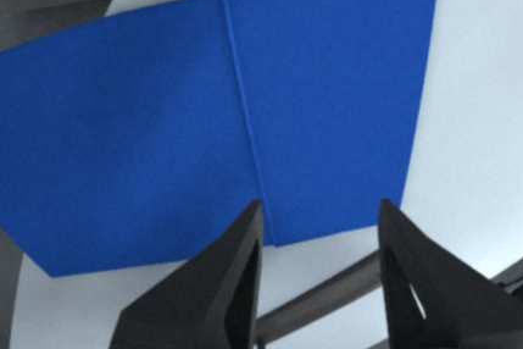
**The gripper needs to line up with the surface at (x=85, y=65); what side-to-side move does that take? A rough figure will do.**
Left by 0.16 m

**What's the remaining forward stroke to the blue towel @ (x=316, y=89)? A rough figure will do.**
Roughly 0.17 m

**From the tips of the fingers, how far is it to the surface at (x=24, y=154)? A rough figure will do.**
Roughly 0.29 m

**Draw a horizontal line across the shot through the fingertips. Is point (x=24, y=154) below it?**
No

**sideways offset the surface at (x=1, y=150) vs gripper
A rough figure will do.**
Left by 0.27 m

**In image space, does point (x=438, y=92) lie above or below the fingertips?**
Above

